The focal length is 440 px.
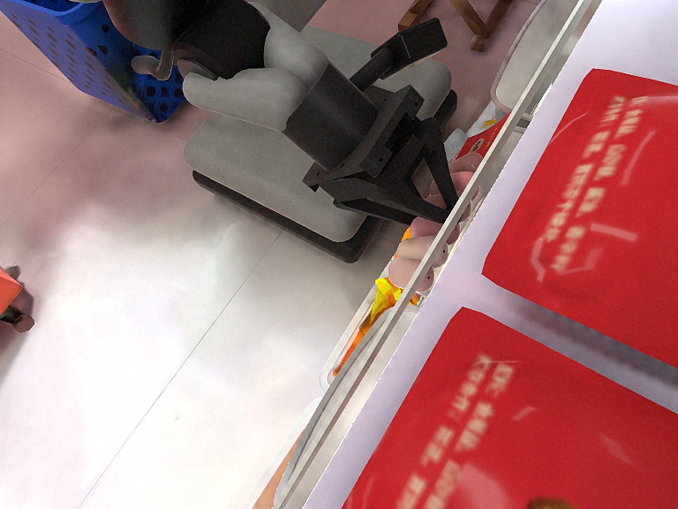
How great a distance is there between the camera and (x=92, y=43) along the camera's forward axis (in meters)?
1.017

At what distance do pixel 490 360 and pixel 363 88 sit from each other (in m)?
0.206

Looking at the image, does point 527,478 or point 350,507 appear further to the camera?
point 350,507

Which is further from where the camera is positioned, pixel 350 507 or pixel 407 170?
pixel 407 170

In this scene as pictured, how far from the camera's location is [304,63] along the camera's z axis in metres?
0.275

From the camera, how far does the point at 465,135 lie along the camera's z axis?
701 mm

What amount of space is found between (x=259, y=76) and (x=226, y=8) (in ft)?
0.159

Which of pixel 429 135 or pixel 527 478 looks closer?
pixel 527 478

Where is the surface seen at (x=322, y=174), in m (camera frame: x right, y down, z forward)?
(-0.012, -0.057, 0.313)

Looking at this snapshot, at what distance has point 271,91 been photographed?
270mm

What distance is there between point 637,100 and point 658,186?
68 millimetres

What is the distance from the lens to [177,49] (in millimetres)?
278

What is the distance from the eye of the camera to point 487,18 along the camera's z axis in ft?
3.910

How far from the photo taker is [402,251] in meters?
0.344

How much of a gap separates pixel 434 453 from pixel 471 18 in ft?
4.031

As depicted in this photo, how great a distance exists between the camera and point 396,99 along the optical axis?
28.0cm

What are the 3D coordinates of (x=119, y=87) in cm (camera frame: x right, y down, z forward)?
(-57.6, -43.9, 114.6)
